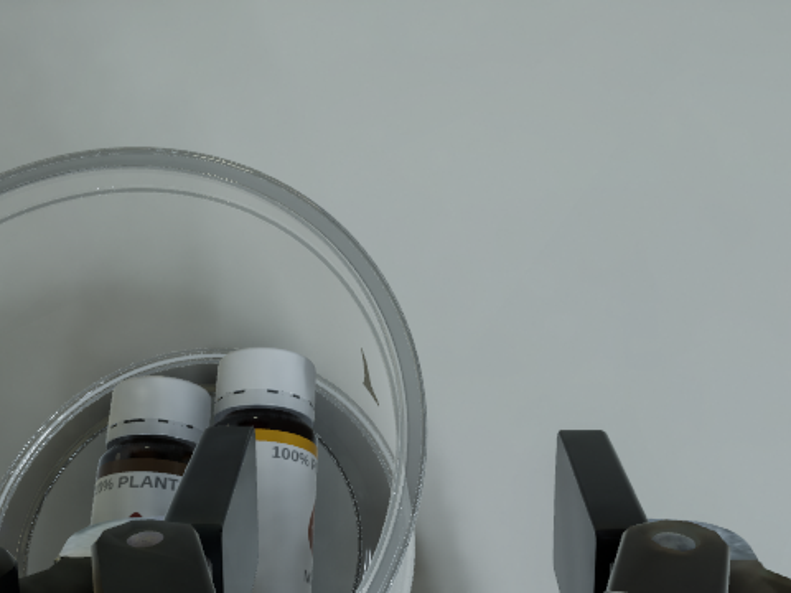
- gripper axis vs the surface at (402, 246): inside 2.2 cm?
- Yes
- Quick one: fingertip distance to the surface at (198, 410)?
- About 10 cm
- Is the surface at (160, 139) inside 10 cm of the manipulator's finger tips?
- No
- Would moving the gripper 6 cm in its pointing direction leave it still before the surface at (402, 246)?
- Yes
